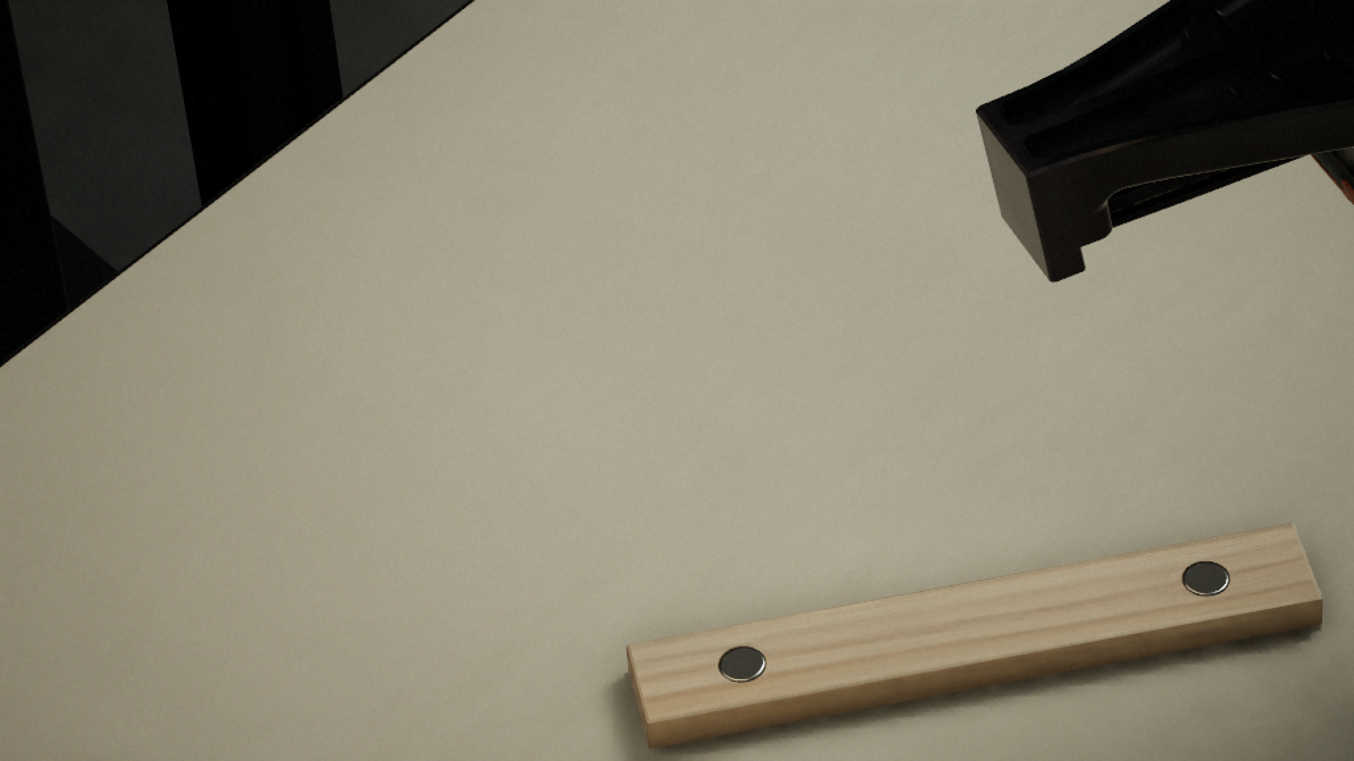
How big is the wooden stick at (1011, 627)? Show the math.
Real span ≈ 10.7 cm
Edge pixels: (636, 697), (1312, 572)
Span in the image = √((1312 - 636)² + (697 - 572)²) = 687 px
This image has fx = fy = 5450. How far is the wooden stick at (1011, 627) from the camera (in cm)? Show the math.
Depth = focal length · real span / span in the image = 5450 · 10.7 / 687 = 84.9 cm
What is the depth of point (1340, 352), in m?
0.892
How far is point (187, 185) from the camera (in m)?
2.036
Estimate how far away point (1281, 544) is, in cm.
85.4
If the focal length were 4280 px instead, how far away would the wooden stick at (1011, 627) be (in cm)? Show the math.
Depth = focal length · real span / span in the image = 4280 · 10.7 / 687 = 66.7 cm
